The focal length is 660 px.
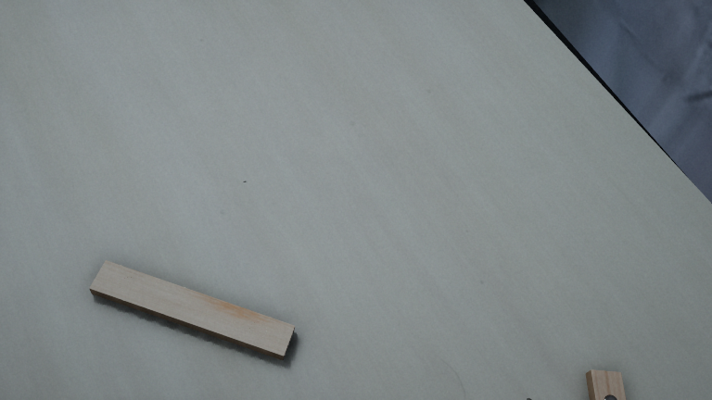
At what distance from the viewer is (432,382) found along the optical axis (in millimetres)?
349

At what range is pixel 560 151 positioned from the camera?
44.7cm

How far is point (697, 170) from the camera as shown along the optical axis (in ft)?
2.02

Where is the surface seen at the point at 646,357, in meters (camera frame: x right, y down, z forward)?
(0.166, 0.090, 0.376)

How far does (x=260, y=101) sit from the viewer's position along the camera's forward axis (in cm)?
42.9

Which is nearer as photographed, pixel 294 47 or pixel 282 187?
pixel 282 187

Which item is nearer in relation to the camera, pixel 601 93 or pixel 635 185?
pixel 635 185

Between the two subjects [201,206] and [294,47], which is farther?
[294,47]

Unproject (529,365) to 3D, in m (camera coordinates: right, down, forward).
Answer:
(0.095, 0.091, 0.363)

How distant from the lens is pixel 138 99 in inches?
16.32

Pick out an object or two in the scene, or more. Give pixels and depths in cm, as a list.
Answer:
- plain wooden stick [236,326]: 34.0 cm

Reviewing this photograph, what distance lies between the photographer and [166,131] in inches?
15.95

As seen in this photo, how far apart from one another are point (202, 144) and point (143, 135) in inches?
1.41

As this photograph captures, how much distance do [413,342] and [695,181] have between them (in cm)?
40.1

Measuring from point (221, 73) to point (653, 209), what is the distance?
11.73 inches

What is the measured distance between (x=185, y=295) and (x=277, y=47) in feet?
0.64

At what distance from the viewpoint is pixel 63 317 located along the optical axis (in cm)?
33.6

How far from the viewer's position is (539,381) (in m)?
0.36
